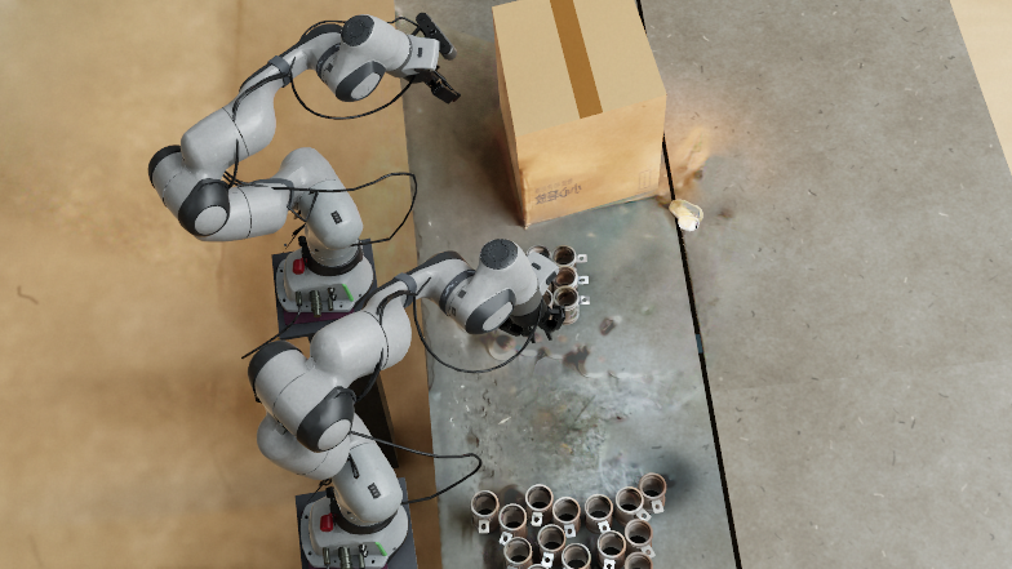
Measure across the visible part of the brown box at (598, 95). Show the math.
True size ≈ 38.3 cm
Edges: (503, 119), (662, 80)
Apparent size = sqrt((662 - 503)^2 + (119 - 80)^2) = 164 px
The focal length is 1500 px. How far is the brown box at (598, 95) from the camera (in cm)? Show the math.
Distance from the camera = focal length * true size / apparent size = 1500 * 38.3 / 164 = 350.3 cm
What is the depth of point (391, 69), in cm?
301.7
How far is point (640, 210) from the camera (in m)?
3.513
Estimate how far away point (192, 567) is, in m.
4.087
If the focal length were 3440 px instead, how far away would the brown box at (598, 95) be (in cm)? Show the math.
Distance from the camera = focal length * true size / apparent size = 3440 * 38.3 / 164 = 803.4 cm
